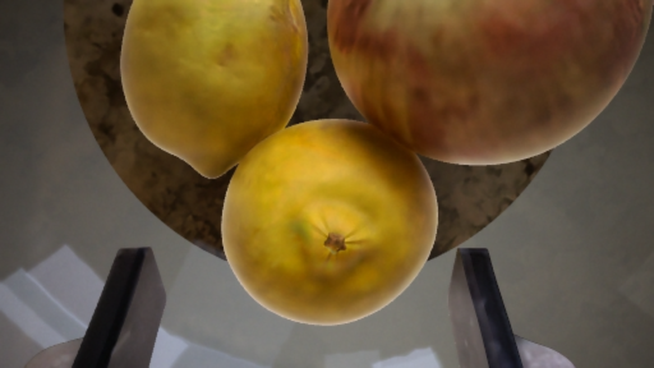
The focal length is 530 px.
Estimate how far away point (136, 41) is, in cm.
14.3
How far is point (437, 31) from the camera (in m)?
0.115
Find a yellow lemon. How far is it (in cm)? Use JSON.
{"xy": [326, 234], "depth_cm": 12.7}
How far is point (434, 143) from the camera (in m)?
0.134
